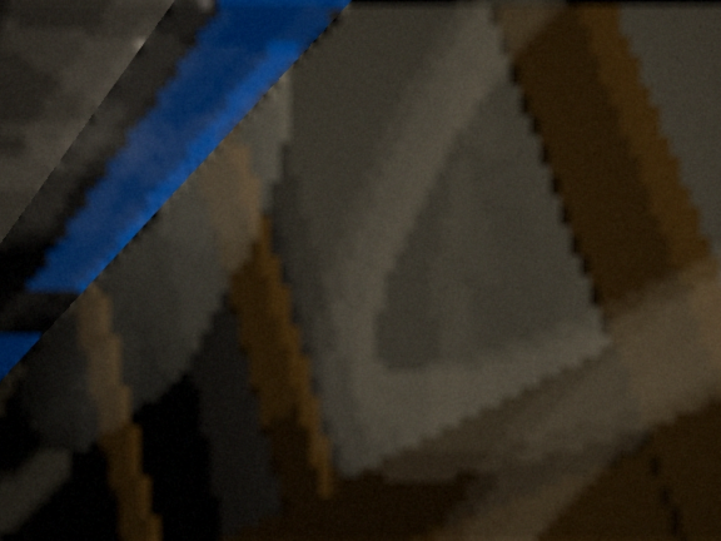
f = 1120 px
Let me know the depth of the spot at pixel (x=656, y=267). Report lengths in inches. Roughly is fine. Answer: 7 inches.
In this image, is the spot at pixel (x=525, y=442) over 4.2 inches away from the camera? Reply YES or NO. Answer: YES.
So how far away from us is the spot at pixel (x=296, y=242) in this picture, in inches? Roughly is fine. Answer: 10 inches.
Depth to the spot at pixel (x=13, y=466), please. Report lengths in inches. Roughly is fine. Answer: 16 inches.
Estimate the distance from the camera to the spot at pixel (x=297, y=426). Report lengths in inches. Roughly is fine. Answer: 10 inches.
